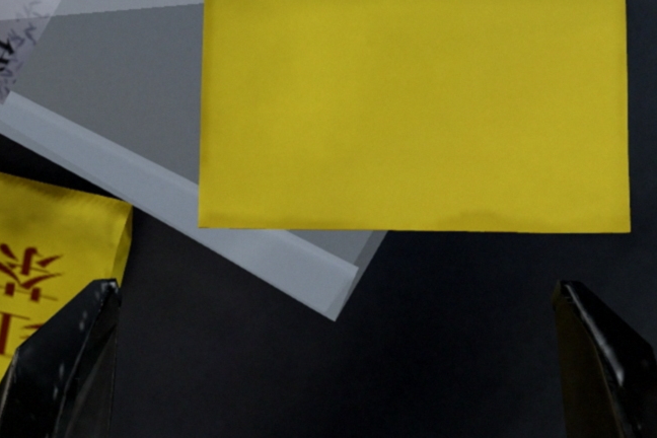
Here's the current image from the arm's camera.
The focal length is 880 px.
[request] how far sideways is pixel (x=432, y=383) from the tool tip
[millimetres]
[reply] 40 millimetres right
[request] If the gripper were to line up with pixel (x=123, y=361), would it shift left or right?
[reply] Left
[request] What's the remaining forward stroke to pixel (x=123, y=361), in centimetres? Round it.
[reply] 9 centimetres
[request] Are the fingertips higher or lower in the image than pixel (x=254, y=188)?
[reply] Lower
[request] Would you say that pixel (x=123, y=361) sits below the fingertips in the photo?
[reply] Yes
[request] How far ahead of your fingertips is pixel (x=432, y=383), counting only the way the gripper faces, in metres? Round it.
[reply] 0.09 metres
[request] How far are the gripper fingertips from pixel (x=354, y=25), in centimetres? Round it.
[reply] 4 centimetres
